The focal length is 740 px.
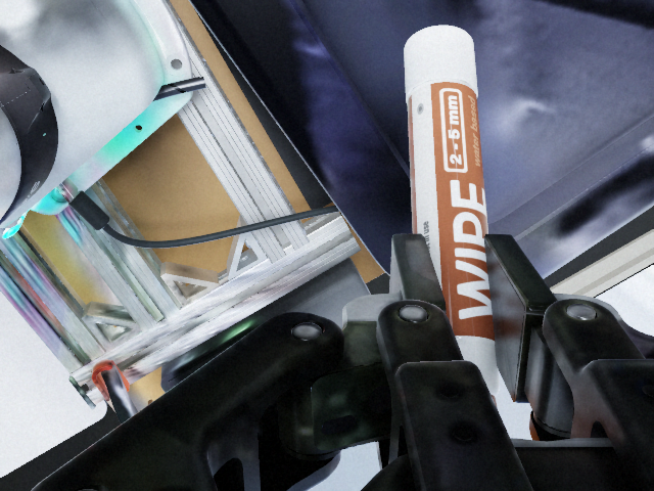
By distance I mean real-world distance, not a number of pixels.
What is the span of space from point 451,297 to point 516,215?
0.332 meters

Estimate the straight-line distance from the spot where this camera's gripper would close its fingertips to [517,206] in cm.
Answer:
32.0

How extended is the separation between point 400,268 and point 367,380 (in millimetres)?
35

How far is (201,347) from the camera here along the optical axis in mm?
662

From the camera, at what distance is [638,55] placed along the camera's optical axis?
451mm

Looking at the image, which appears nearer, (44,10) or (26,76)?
(26,76)

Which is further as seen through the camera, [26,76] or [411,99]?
[26,76]

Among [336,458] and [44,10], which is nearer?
[336,458]

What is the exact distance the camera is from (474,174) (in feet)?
0.562

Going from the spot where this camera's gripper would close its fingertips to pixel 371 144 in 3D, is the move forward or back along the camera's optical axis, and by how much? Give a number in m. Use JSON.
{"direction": "forward", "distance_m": 0.243}

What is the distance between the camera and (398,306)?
0.129 m

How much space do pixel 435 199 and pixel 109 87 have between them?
1.200ft

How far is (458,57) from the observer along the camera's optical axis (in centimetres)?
18.2

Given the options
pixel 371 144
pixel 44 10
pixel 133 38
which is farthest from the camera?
pixel 133 38

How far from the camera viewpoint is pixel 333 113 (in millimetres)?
404

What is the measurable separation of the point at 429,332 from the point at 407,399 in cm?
2.5

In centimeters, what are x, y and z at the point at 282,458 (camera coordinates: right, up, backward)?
(-0.8, -3.6, -12.6)

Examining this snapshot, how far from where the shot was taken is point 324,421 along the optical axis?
0.121 meters

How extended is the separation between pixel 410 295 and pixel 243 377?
1.68 inches

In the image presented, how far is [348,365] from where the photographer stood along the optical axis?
121 millimetres

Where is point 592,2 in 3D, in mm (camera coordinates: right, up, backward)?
(155, 142, -430)

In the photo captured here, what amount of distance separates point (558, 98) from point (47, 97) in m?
0.308

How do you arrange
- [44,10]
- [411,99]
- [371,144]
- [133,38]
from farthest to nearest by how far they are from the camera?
[133,38], [44,10], [371,144], [411,99]

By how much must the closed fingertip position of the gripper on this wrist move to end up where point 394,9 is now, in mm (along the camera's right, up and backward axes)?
(9, 137, -236)

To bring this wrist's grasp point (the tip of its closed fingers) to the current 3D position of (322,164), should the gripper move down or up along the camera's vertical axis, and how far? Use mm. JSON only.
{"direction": "up", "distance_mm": 53}

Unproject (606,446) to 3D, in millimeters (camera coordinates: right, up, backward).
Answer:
(38, -27, -100)

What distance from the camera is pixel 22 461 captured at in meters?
0.729
